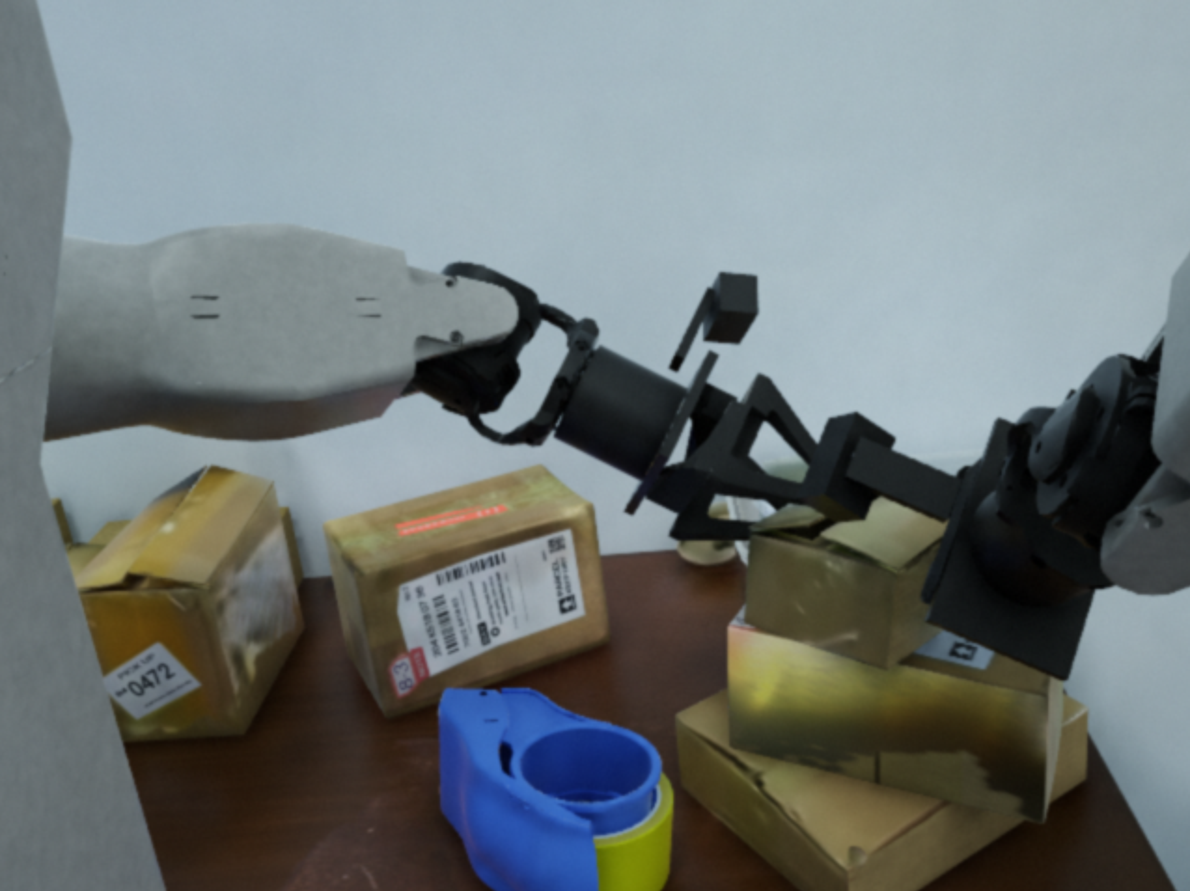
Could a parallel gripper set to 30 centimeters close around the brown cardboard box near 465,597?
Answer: Yes
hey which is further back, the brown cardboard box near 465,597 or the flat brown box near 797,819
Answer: brown cardboard box
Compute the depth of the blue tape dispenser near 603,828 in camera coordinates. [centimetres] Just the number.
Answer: 62.2
